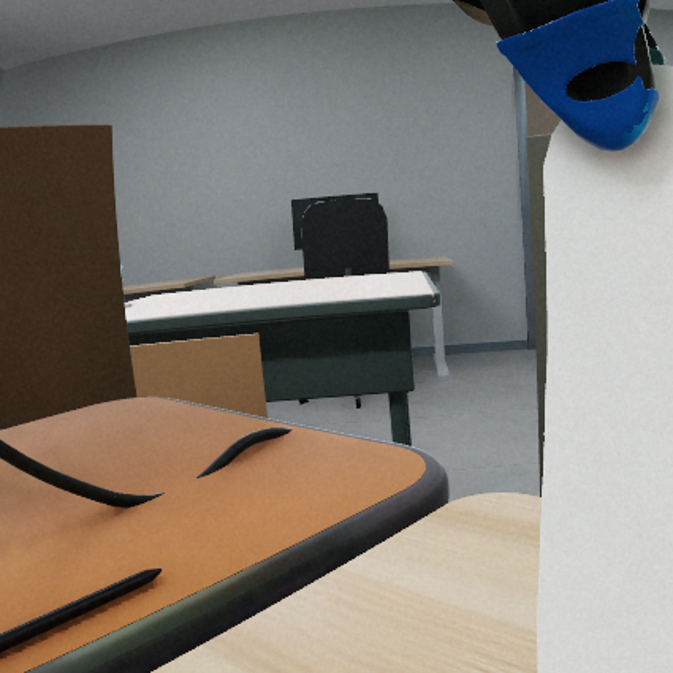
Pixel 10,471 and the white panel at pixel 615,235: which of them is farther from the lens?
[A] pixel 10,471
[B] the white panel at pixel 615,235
[A]
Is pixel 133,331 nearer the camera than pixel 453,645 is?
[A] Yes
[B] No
[B]
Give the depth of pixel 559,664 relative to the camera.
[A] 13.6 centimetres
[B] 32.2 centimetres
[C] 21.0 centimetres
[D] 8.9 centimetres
[A]
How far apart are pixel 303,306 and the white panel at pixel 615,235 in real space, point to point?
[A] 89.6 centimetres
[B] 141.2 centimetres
[A]
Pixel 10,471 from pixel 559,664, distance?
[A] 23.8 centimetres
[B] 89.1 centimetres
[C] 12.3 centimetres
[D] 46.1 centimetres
[D]
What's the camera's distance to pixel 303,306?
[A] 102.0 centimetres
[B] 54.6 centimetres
[A]
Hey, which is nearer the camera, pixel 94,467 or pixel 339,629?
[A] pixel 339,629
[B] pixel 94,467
[A]
